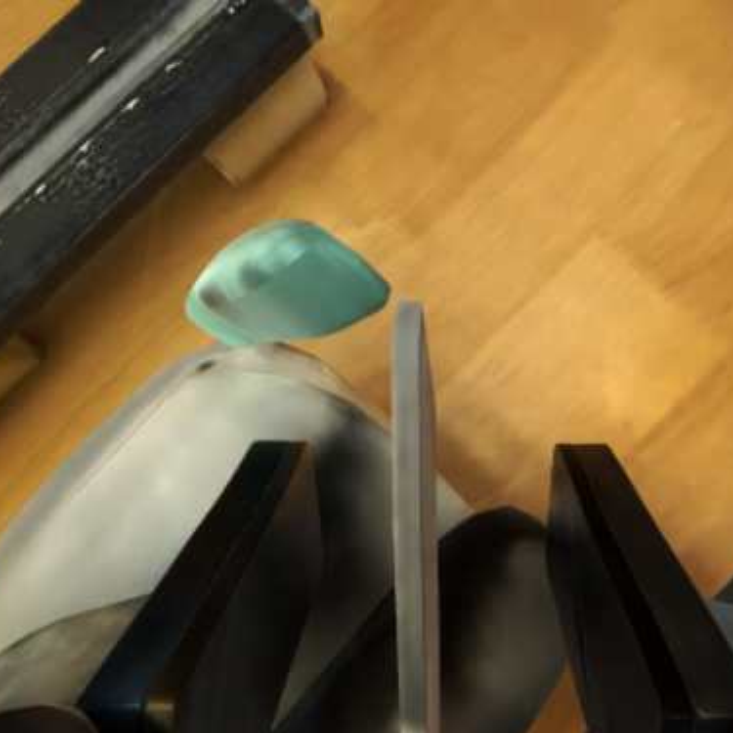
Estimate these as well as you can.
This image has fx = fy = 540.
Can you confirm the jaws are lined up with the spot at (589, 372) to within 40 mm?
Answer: no
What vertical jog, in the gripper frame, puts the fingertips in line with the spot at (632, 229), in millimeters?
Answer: 11 up
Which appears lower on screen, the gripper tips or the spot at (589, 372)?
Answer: the gripper tips
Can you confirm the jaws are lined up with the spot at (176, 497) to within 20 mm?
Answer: no
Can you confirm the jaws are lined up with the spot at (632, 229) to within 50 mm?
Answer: no
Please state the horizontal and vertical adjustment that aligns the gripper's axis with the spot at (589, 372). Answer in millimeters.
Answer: 65 right, then 46 down
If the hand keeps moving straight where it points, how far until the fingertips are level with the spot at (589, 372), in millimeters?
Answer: 158
